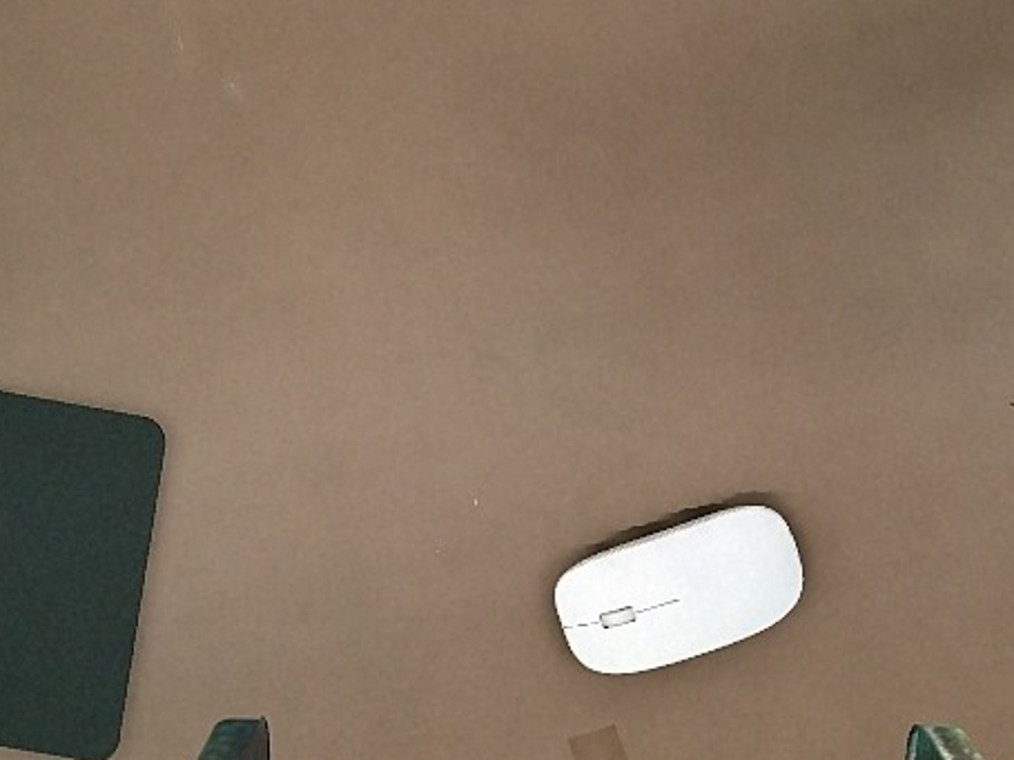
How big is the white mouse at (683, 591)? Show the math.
Physical size ≈ 11.2 cm
Opposite edges: (564, 631), (797, 553)
Size in pixels = √((797 - 564)² + (631 - 553)²) = 246 px
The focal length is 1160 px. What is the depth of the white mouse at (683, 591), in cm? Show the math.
Distance from the camera = focal length × physical size / size in pixels = 1160 × 11.2 / 246 = 52.8 cm
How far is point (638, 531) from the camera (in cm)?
53.8
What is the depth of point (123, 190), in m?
0.52
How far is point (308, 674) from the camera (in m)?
0.54
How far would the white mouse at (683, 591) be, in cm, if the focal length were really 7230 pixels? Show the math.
Distance from the camera = focal length × physical size / size in pixels = 7230 × 11.2 / 246 = 329.2 cm
